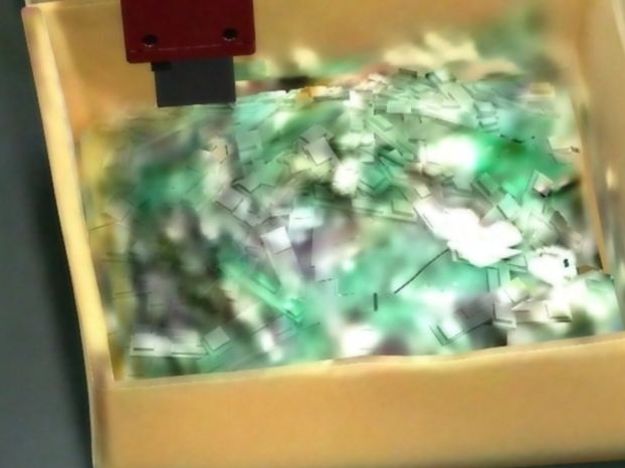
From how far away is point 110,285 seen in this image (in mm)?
1475

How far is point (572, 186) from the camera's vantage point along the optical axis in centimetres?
151.7

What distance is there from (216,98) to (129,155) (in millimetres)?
77

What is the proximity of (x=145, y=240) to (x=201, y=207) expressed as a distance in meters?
0.024

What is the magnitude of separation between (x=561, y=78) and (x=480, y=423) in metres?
0.208

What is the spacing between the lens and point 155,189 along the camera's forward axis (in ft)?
4.890

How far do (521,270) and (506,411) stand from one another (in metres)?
0.063

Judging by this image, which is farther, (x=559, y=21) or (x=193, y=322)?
(x=559, y=21)

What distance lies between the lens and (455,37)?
1556 millimetres

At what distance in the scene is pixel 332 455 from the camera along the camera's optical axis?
4.672 feet

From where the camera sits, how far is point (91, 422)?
4.668 ft

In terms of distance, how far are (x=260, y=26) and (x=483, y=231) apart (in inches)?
5.07

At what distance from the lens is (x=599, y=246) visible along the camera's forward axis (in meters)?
1.518

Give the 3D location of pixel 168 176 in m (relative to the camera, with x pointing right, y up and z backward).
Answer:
(-0.053, 0.021, -1.499)

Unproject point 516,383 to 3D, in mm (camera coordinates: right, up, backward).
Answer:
(71, -52, -1411)

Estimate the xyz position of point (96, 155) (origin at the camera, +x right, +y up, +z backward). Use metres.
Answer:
(-0.081, 0.030, -1.528)

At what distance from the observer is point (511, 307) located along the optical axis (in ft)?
4.746

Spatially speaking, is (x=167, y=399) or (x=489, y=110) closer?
(x=167, y=399)

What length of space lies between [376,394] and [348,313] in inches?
1.43

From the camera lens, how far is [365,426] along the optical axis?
1.416m

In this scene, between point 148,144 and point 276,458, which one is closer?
point 276,458
